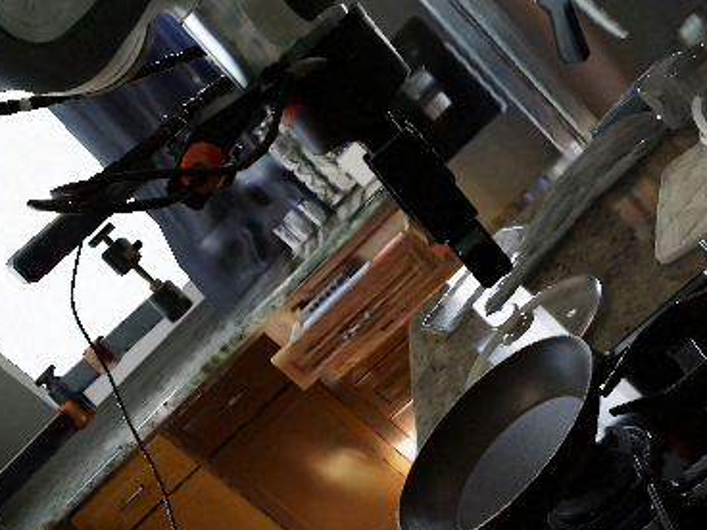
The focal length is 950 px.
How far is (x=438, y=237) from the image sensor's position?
19.85 inches

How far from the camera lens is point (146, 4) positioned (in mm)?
494

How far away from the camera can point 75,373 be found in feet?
3.15

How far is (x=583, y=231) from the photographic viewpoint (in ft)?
3.82

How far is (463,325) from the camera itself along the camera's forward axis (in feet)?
4.09

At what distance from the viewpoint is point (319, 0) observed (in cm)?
48.1

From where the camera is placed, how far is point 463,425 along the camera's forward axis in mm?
799

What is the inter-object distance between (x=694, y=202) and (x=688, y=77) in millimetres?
188

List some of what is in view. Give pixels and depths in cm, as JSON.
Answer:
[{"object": "frying pan", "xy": [550, 431], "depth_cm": 71.7}]

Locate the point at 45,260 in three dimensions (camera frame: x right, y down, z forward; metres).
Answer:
(-0.282, -0.003, 0.893)

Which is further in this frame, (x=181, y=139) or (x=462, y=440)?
(x=462, y=440)

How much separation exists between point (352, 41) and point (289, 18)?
0.136 ft

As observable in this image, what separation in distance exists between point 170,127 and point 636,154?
2.574ft

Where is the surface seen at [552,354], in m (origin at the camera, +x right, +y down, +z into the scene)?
(0.160, 0.072, 0.755)

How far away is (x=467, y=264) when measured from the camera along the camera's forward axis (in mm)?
537

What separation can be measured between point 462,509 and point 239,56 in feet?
1.32
